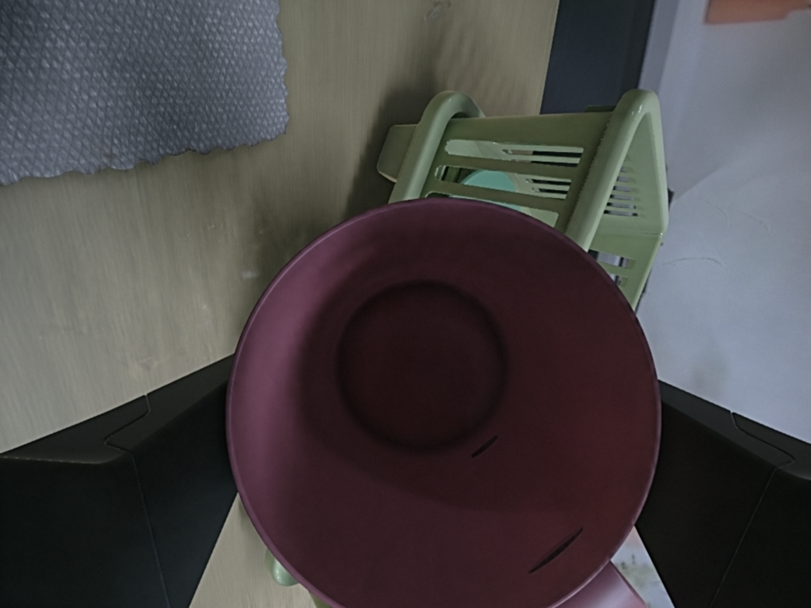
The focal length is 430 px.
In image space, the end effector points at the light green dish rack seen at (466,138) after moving up.
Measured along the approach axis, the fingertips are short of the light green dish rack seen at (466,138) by 22.7 centimeters.
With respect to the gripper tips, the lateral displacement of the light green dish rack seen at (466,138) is 4.3 centimeters right.
